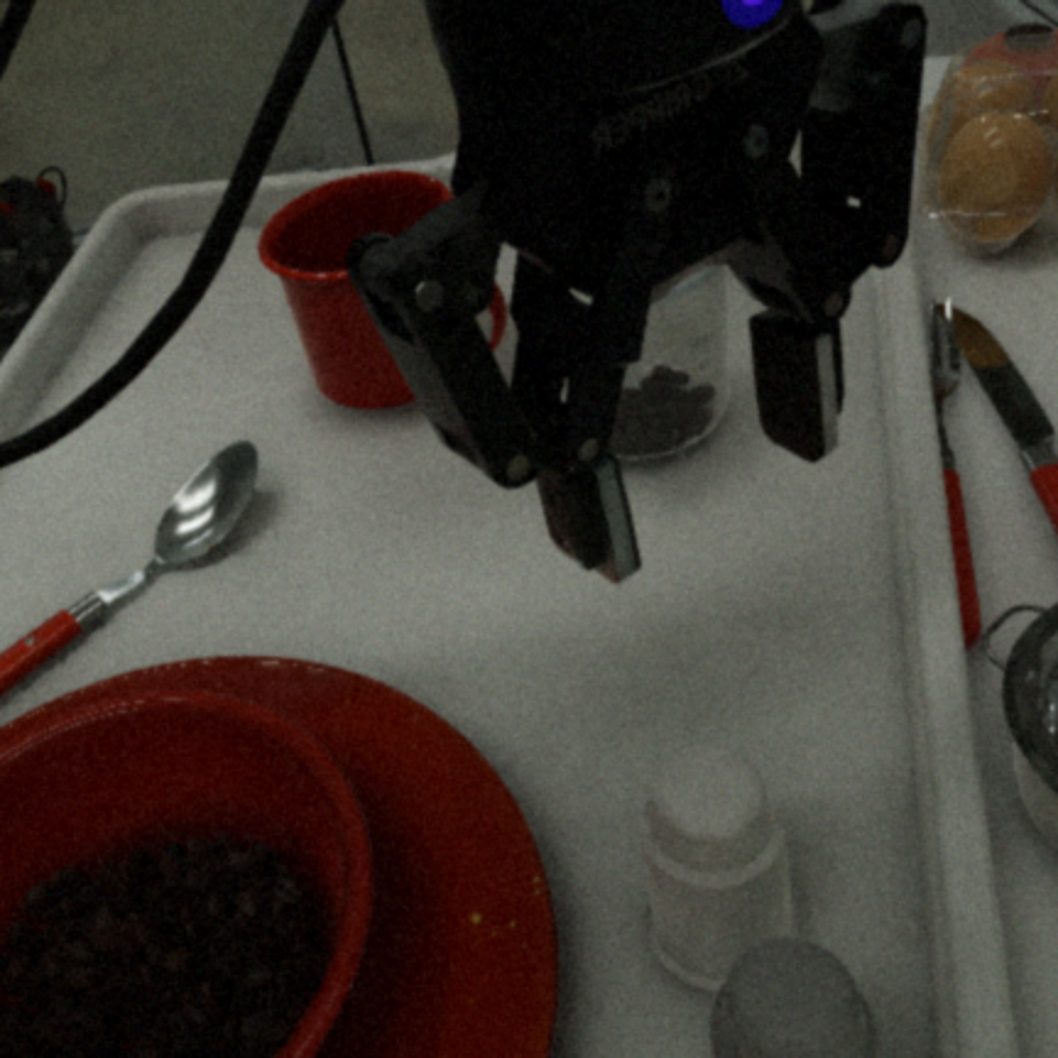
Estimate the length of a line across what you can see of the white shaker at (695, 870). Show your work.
Actual size ≈ 3.8 cm
Edge pixels: (646, 879), (788, 856)
Apparent size = √((788 - 646)² + (879 - 856)²) = 144 px
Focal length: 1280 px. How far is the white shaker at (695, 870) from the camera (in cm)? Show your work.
Distance = focal length × actual size / apparent size = 1280 × 3.8 / 144 = 33.8 cm
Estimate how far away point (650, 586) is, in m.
0.486
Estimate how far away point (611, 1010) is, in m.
0.369
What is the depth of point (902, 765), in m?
0.406
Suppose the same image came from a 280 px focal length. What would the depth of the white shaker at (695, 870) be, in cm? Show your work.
Distance = focal length × actual size / apparent size = 280 × 3.8 / 144 = 7.4 cm
